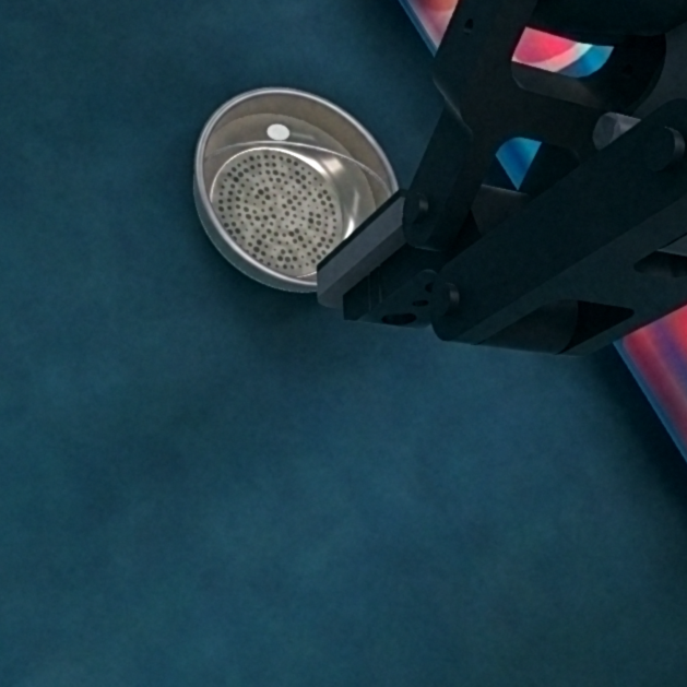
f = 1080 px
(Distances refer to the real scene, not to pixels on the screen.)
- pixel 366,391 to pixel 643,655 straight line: 9.5 cm
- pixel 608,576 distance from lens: 26.8 cm
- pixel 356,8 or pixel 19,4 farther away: pixel 356,8
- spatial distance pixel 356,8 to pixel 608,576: 16.5 cm
